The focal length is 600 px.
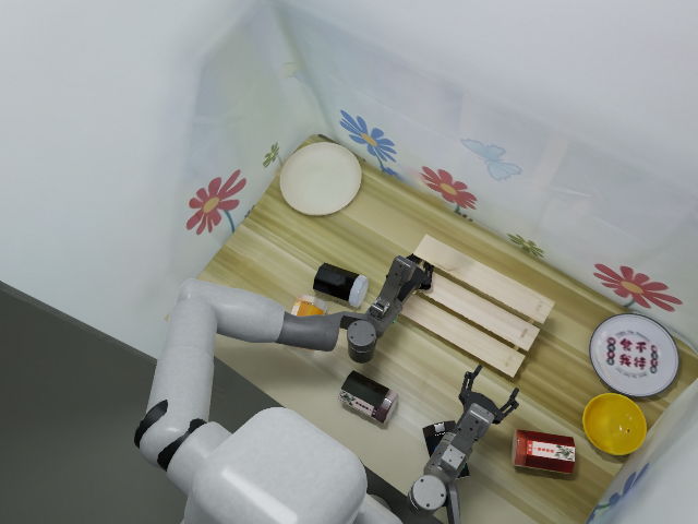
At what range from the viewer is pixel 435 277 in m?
1.323

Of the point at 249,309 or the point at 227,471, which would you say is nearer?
the point at 227,471

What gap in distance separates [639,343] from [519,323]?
276 millimetres

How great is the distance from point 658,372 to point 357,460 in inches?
35.75

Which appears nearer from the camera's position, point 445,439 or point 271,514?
point 271,514

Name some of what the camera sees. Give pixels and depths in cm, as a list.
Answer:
- red jam jar [557, 457]: 117.9 cm
- yellow bowl [616, 431]: 124.4 cm
- cream plate [313, 177]: 155.8 cm
- wooden tiered shelf [495, 282]: 125.4 cm
- dark jam jar [353, 394]: 127.5 cm
- white printed plate [642, 355]: 128.7 cm

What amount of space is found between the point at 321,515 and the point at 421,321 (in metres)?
0.813

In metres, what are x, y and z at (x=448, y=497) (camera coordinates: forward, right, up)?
(1.034, 0.172, -0.405)

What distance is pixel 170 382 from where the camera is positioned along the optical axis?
0.882 meters

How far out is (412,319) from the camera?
1344mm

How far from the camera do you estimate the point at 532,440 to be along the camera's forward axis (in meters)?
1.196

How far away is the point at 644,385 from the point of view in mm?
1258

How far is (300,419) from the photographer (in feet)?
2.108

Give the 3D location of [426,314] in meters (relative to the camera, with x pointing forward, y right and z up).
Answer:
(1.342, 0.174, -0.118)

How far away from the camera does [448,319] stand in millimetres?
1331

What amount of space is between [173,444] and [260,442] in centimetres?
26.8

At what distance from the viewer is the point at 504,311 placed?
127.4 cm

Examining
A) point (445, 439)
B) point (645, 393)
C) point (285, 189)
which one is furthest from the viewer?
point (285, 189)
